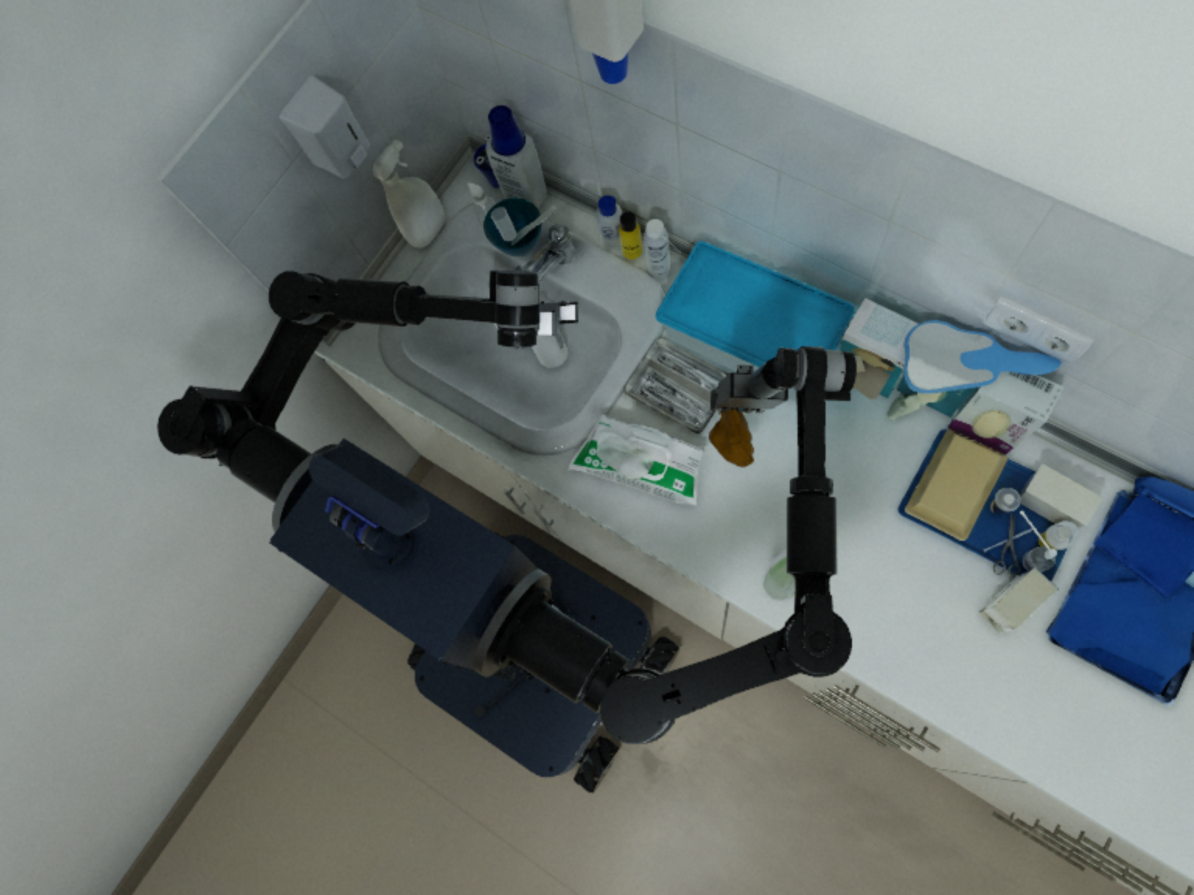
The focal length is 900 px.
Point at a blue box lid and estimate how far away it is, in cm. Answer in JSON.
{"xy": [731, 291], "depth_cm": 175.8}
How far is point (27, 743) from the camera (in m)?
1.822
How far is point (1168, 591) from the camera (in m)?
1.599
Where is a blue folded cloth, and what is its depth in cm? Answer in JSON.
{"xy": [1152, 555], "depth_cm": 161.1}
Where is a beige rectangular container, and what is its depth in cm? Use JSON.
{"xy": [964, 462], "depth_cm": 166.3}
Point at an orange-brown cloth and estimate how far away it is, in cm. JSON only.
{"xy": [722, 434], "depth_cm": 160.2}
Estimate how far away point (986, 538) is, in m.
1.683
